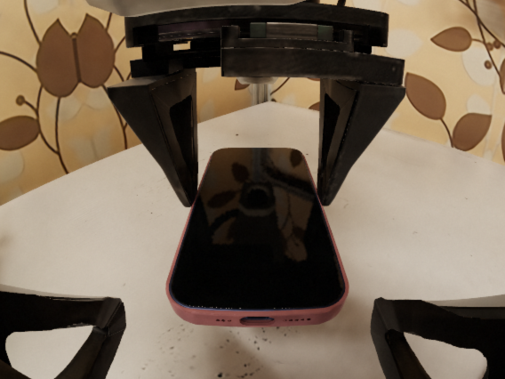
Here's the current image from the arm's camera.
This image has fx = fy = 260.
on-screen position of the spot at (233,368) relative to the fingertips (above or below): below
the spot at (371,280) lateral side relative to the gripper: right
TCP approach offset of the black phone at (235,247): 3cm
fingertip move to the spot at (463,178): 31cm right; 5cm up; 23cm forward
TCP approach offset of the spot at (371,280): 10cm
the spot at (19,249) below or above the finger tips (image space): above
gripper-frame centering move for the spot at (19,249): 26cm left; 3cm down
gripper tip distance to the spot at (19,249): 28cm
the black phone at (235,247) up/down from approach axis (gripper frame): 2cm up
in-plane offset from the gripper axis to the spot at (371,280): 9cm right; 3cm down
